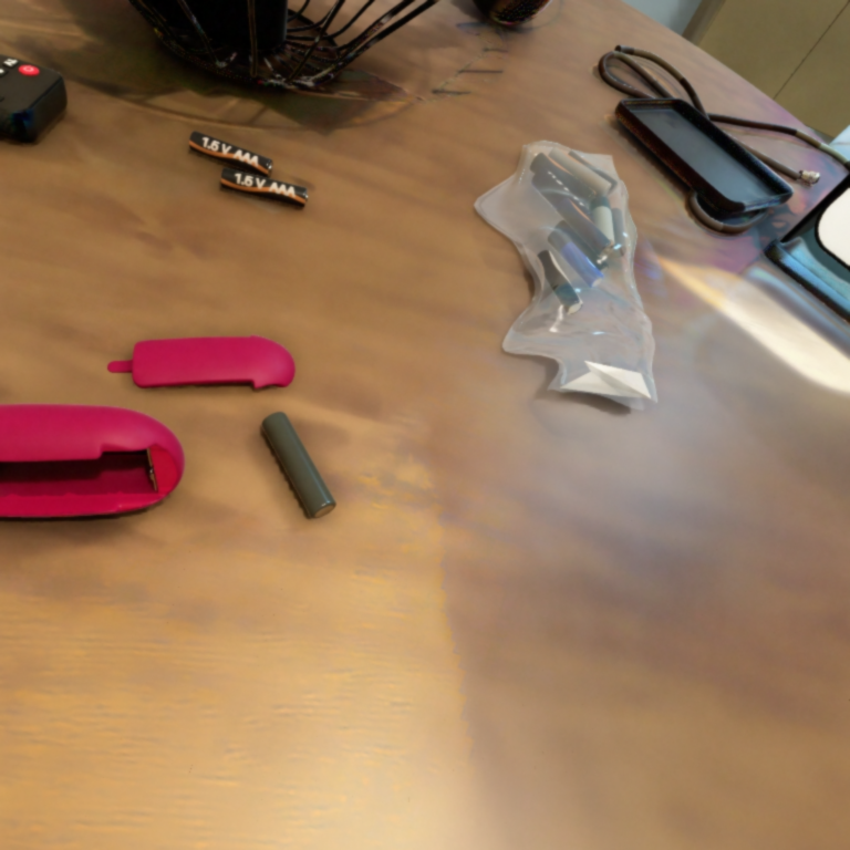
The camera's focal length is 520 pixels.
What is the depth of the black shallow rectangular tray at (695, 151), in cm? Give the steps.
Physical size: about 15.5 cm
Edge pixels: (630, 98), (765, 207)
Apparent size = sqrt((765 - 630)^2 + (207 - 98)^2) = 174 px
Depth = focal length * physical size / apparent size = 520 * 15.5 / 174 = 46.3 cm
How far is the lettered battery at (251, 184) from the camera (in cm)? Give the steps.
Physical size: about 4.4 cm
Edge pixels: (221, 177), (307, 198)
Apparent size = sqrt((307 - 221)^2 + (198 - 177)^2) = 89 px
Depth = focal length * physical size / apparent size = 520 * 4.4 / 89 = 25.7 cm
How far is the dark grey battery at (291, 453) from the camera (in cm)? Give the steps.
Physical size: about 4.4 cm
Edge pixels: (270, 415), (326, 514)
Apparent size = sqrt((326 - 270)^2 + (514 - 415)^2) = 114 px
Depth = focal length * physical size / apparent size = 520 * 4.4 / 114 = 20.1 cm
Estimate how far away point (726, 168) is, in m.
0.459
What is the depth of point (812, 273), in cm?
38.7
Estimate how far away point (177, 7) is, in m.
0.325
